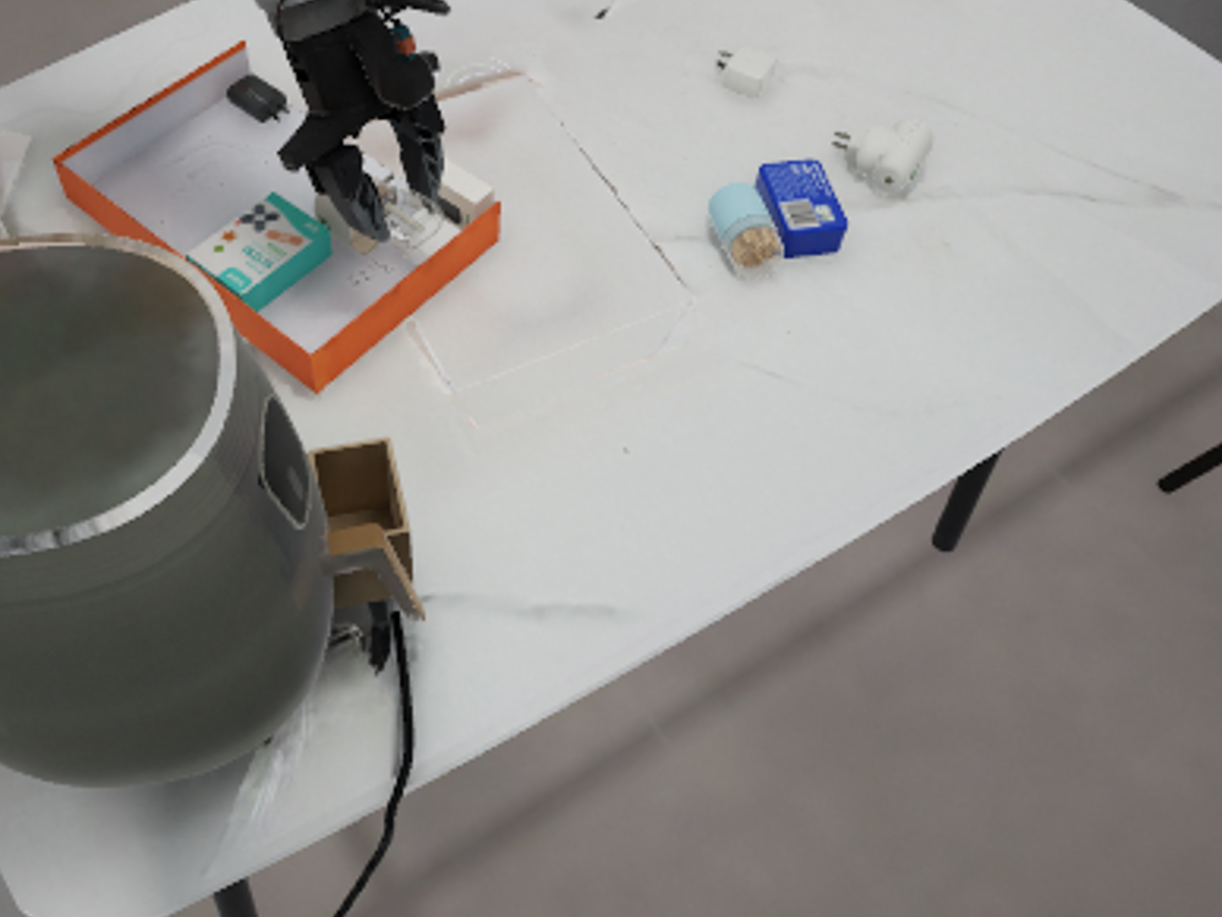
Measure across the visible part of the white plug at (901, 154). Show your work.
Real size ≈ 6.8 cm
Edge pixels: (854, 164), (932, 149)
Apparent size = √((932 − 854)² + (164 − 149)²) = 79 px
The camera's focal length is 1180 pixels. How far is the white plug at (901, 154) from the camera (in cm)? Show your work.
Distance from the camera = focal length × real size / apparent size = 1180 × 6.8 / 79 = 101.6 cm
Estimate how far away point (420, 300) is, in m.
0.96
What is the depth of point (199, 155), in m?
1.06
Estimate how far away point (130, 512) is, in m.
0.51
